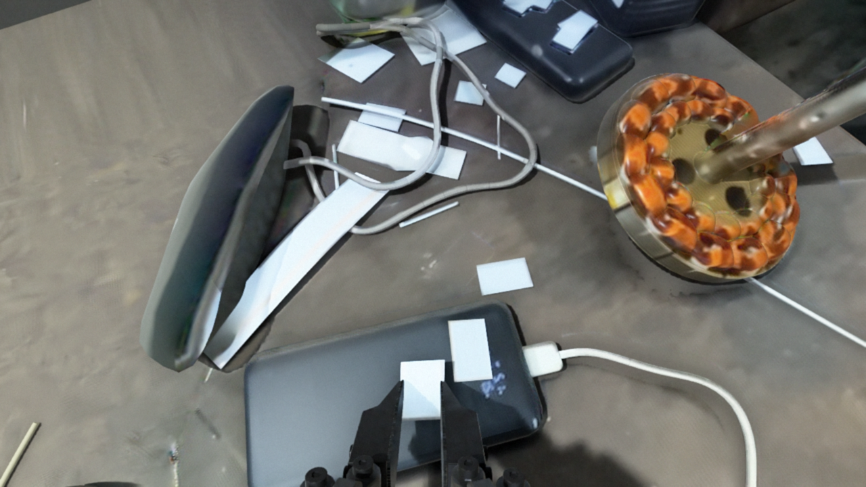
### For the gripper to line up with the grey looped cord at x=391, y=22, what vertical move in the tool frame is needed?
up by 209 millimeters

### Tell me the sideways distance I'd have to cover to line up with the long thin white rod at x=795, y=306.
right by 211 millimeters

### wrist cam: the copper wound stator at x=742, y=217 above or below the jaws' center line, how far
up by 72 millimeters

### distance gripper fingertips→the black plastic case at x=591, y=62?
249 millimeters

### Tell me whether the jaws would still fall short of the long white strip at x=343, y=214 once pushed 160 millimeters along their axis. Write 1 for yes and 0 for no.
0

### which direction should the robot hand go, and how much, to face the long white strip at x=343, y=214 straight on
left by 50 millimeters and up by 71 millimeters

